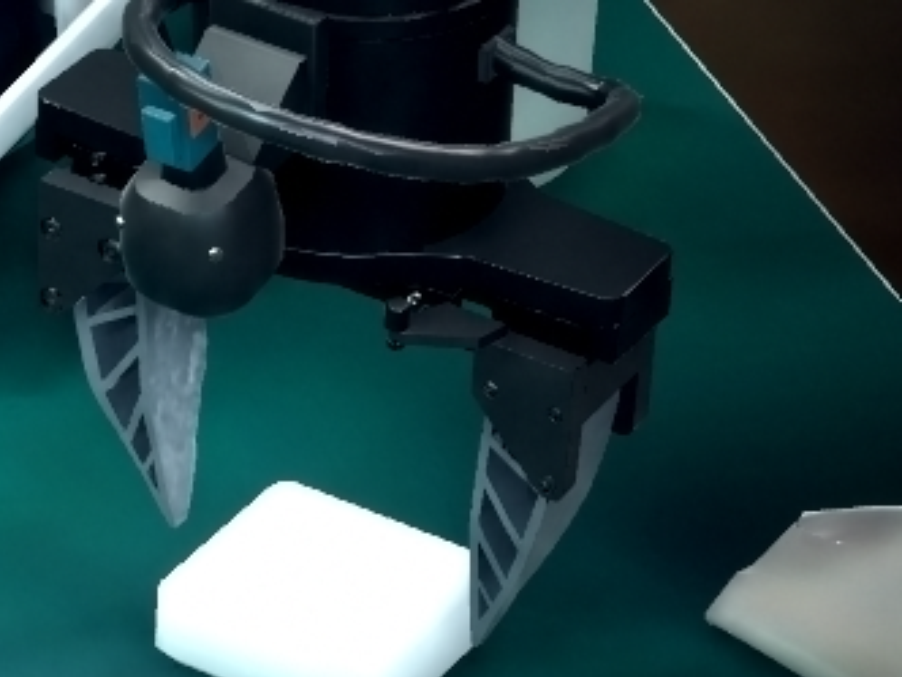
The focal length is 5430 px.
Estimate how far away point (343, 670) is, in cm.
116.1
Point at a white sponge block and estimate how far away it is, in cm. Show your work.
Location: (256, 596)
Opposite edges: (193, 552), (456, 660)
Span in pixels = sqrt((456 - 193)^2 + (660 - 552)^2) = 284 px
Real span ≈ 6.2 cm
Distance = focal length * real span / span in pixels = 5430 * 6.2 / 284 = 118.5 cm
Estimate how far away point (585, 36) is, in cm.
133.9
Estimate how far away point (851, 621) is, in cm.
120.2
